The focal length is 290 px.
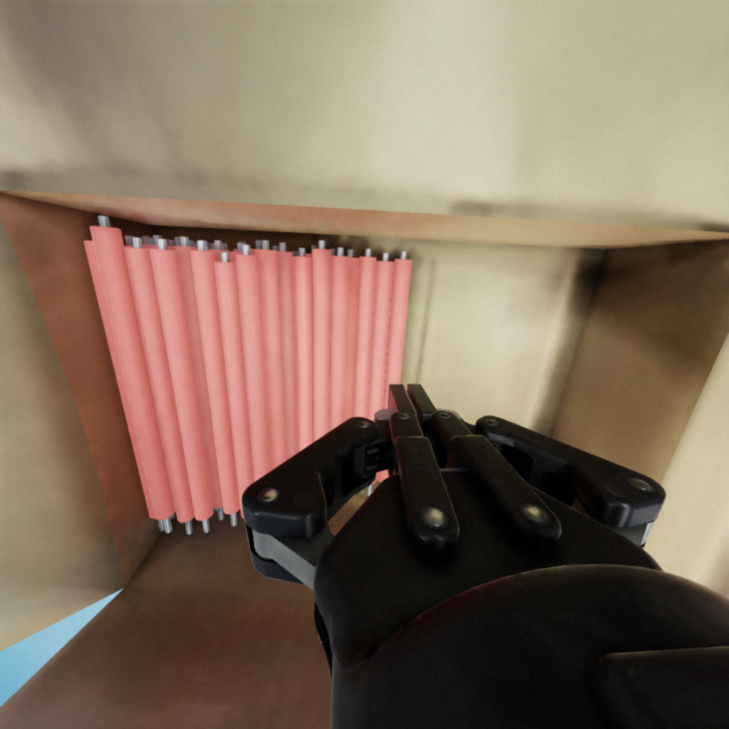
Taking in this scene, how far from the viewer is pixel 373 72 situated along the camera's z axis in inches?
4.55

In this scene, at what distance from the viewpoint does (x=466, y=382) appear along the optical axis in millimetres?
283

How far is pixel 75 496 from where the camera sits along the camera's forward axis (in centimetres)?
19.6

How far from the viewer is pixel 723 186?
0.133 meters

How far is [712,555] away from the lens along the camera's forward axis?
18.1 cm

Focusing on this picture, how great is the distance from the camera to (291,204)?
145 mm

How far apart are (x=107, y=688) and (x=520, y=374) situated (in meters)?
0.361

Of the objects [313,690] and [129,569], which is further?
[129,569]

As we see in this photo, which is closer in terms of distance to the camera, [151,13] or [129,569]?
[151,13]

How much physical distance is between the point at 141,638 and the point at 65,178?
0.277m

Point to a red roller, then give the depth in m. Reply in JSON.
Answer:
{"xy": [180, 335], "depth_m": 0.205}

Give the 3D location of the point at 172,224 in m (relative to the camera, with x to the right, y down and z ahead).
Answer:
(-0.156, -0.114, 0.237)

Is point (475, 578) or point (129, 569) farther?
point (129, 569)

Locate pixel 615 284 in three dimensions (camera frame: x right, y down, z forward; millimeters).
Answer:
(198, -63, 230)

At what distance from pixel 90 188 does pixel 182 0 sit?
9.0cm

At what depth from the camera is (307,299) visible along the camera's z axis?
0.764 feet

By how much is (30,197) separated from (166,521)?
24.1cm

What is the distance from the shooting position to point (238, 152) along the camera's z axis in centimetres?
13.3

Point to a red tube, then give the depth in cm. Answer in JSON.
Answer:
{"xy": [380, 363], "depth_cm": 26.5}
